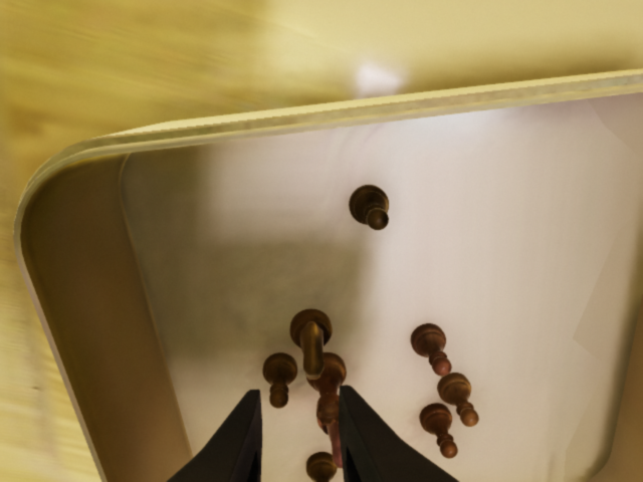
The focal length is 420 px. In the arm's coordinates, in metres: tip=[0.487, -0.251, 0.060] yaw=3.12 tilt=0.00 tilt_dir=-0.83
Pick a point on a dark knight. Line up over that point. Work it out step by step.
Dark knight: at (318, 332)
Spot straight below the gripper: (297, 329)
Offset right in the image ≈ 0.007 m
Offset up in the image ≈ 0.003 m
Image right, in the arm's axes = (cos(yaw), sin(yaw)) = (cos(3.12), sin(3.12)) = (-1.000, 0.022)
Image up, in the arm's axes = (-sin(yaw), cos(yaw)) = (-0.022, -1.000)
Move = offset right × image right + offset up × image up = 0.007 × (-1.000, 0.022) + 0.003 × (-0.022, -1.000) = (-0.007, -0.003) m
Goal = tip + move = (0.487, -0.251) + (-0.007, -0.003) = (0.480, -0.254) m
Distance to move = √((-0.007)² + (-0.003)²) = 0.008 m
Lined up already (within 0.02 m)? 0.008 < 0.02, so yes
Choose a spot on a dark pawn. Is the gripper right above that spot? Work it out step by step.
Dark pawn: at (364, 197)
Spot straight below the gripper: (297, 329)
Offset right in the image ≈ 0.022 m
Offset up in the image ≈ 0.047 m
Image right, in the arm's axes = (cos(yaw), sin(yaw)) = (cos(3.12), sin(3.12)) = (-1.000, 0.022)
Image up, in the arm's axes = (-sin(yaw), cos(yaw)) = (-0.022, -1.000)
Move = offset right × image right + offset up × image up = 0.022 × (-1.000, 0.022) + 0.047 × (-0.022, -1.000) = (-0.023, -0.047) m
Goal = tip + move = (0.487, -0.251) + (-0.023, -0.047) = (0.464, -0.298) m
Distance to move = √((-0.023)² + (-0.047)²) = 0.052 m
Lined up (within 0.02 m)? 0.052 ≥ 0.02, so no
